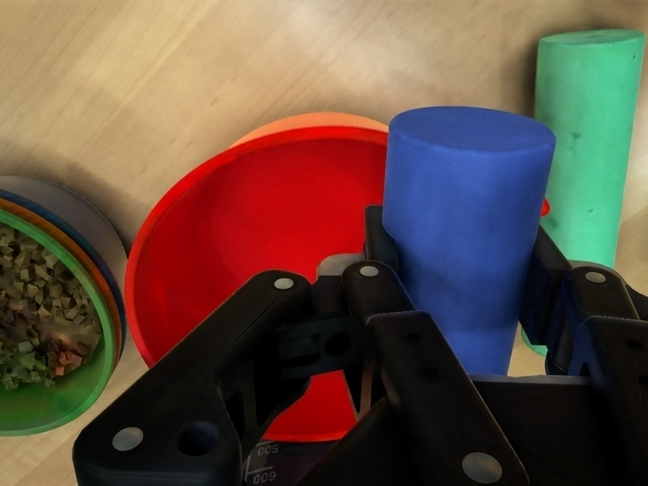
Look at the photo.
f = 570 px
Q: If you measured from the camera, would point [579, 223] or point [365, 480] be closer?
A: point [365, 480]
Q: Camera distance of point [359, 66]?
A: around 10.1 inches
Q: How far into the scene is point [464, 424], counting from the camera?
A: around 3.0 inches
Q: If I'm looking through this camera, how far away is point [119, 398]?
A: around 3.4 inches
Q: what is distance of point [309, 20] to the camera
A: around 9.8 inches
Q: Compute the norm of the vector from point [309, 20] to point [258, 174].
A: around 2.9 inches
Q: Let me know whether point [258, 174] is farther from the camera than 19 inches. (yes/no)
A: no
